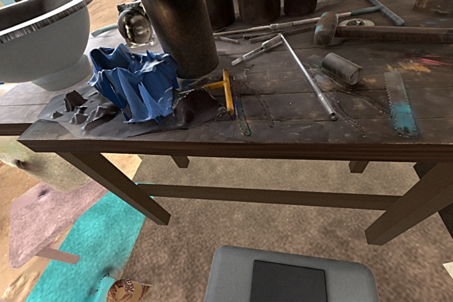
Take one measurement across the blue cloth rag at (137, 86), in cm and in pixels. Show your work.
True size ≈ 13.2 cm
Edge pixels: (92, 76), (173, 94)
Apparent size = √((173 - 92)² + (94 - 76)²) = 83 px
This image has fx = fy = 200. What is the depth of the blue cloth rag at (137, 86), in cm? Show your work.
Depth = focal length × true size / apparent size = 200 × 13.2 / 83 = 31.8 cm
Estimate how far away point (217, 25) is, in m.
0.485
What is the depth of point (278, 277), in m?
0.556
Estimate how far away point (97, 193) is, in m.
0.806
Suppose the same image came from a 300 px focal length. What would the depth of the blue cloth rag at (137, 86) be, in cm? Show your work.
Depth = focal length × true size / apparent size = 300 × 13.2 / 83 = 47.7 cm
